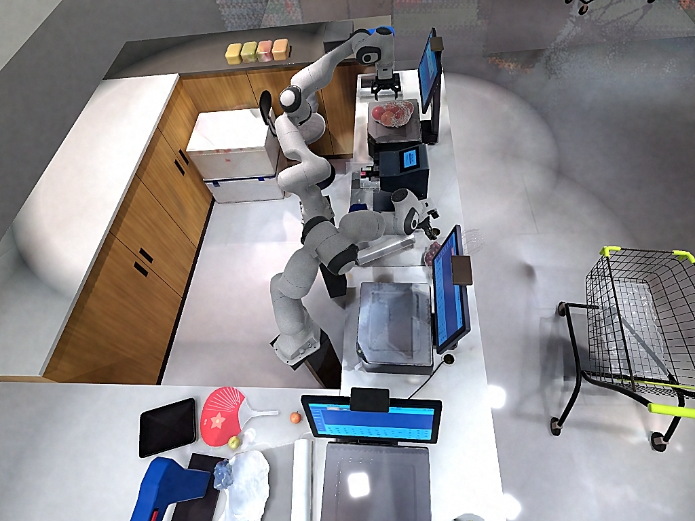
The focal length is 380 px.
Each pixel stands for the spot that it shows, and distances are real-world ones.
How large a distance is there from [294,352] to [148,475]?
658 mm

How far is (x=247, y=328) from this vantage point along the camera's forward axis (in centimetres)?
268.5

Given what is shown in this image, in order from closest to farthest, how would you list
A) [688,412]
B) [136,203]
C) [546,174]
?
[688,412]
[136,203]
[546,174]

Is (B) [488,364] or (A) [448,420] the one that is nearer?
(A) [448,420]

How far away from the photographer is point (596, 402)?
2185 millimetres

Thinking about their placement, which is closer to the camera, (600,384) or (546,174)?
(600,384)

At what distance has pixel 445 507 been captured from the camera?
134.9cm

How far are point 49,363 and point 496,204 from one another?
2.951m

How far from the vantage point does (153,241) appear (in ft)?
8.160

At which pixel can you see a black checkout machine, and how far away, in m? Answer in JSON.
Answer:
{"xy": [457, 273], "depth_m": 1.179}

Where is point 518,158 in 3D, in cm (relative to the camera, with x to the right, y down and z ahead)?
(143.7, -85.7, 321.5)

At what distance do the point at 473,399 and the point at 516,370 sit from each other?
3.170 ft

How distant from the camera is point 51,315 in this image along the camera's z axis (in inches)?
71.36

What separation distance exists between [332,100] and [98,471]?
2.659 metres

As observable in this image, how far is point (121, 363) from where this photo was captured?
7.142 feet

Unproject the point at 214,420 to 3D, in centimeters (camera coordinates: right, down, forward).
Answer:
(-55.5, 66.6, 159.7)

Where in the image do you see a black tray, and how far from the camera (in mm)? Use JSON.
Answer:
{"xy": [180, 431], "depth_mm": 1590}

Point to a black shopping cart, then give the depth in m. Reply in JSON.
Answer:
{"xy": [643, 346], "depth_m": 1.837}

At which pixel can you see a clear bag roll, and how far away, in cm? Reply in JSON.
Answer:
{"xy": [378, 254], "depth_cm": 187.5}

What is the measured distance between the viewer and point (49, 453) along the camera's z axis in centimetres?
160.8

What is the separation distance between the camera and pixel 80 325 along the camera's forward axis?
1.903m
